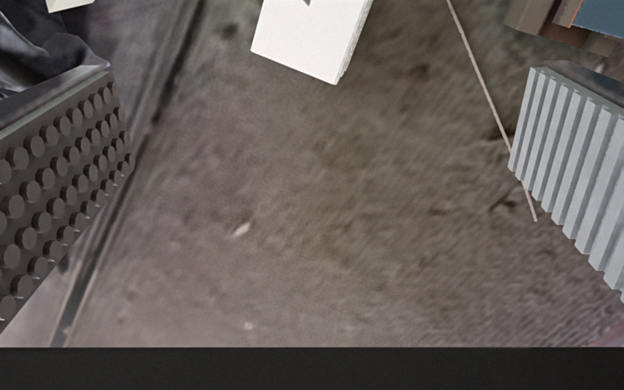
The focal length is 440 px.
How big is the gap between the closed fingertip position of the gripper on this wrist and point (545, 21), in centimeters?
10.0

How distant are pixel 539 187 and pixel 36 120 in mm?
86

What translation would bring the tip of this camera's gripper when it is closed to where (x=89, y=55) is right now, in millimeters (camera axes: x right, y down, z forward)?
(-99, -39, 89)

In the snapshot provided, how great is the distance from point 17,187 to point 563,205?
0.084 metres

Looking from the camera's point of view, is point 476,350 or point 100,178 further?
point 100,178

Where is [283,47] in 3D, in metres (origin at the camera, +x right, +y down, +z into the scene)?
(-0.010, -0.052, 0.154)

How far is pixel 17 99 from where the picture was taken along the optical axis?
0.069 m

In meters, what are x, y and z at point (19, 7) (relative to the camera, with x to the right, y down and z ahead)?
(-0.126, -0.081, 0.190)

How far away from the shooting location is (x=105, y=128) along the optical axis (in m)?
0.083

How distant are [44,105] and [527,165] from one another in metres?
0.088

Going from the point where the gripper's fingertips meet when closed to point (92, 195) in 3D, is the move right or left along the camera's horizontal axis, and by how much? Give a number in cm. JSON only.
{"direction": "left", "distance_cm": 4.2}

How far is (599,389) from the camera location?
0.023 metres

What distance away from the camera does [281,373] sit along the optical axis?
24mm

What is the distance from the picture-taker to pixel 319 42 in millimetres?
151

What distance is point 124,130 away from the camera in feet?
0.307

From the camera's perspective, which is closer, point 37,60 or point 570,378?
point 570,378

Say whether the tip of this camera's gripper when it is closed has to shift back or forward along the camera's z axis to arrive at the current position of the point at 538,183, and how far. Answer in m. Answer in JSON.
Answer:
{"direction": "back", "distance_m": 0.021}

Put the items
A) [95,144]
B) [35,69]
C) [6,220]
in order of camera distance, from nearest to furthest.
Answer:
[6,220] < [95,144] < [35,69]

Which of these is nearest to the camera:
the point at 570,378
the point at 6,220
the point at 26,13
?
the point at 570,378

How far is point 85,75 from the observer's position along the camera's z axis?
82 millimetres

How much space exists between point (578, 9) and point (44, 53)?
18.9 centimetres

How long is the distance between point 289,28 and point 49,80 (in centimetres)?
9.0

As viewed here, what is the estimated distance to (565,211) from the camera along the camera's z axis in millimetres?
75

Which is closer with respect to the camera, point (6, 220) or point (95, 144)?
point (6, 220)

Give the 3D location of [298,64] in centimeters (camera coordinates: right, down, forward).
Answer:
(-0.5, -4.6, 15.5)

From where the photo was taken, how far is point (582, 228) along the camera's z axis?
2.74 inches
